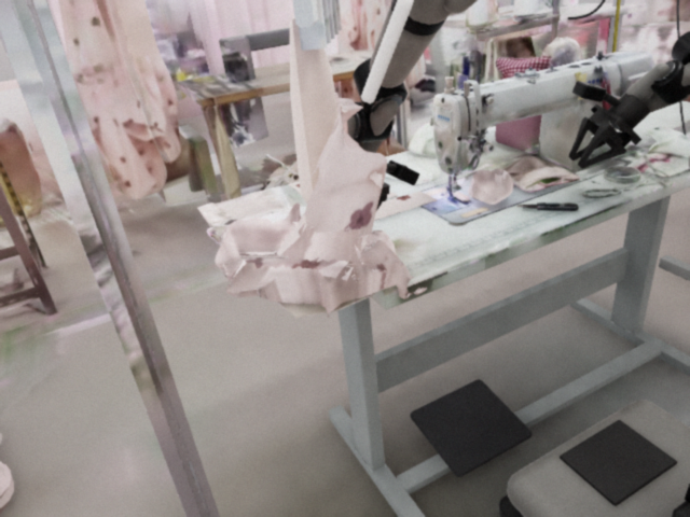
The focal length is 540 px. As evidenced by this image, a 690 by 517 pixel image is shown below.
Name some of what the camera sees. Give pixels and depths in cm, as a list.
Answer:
- grey metal post [35, 79]: 70.6 cm

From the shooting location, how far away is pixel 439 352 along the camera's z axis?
149.1cm

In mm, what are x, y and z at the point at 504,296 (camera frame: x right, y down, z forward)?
(628, 151, 2146)

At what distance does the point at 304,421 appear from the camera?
1679 millimetres

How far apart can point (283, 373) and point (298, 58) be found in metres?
1.469

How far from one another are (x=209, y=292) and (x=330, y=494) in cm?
120.5

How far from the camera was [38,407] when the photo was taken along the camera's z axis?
185.8 centimetres

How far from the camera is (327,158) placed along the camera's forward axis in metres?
0.627

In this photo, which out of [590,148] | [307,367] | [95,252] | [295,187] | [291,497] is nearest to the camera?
[95,252]

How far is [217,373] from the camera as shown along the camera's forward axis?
6.299 ft

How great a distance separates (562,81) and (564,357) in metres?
1.050

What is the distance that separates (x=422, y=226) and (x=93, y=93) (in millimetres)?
1940

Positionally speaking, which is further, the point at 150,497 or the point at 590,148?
the point at 150,497

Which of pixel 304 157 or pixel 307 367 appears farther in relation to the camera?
pixel 307 367

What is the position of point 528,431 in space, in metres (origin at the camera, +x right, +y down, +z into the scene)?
(0.506, 0.476, 1.496)

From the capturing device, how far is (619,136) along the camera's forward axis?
3.191 feet

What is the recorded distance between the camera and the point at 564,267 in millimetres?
2284

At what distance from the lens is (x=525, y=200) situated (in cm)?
108.3
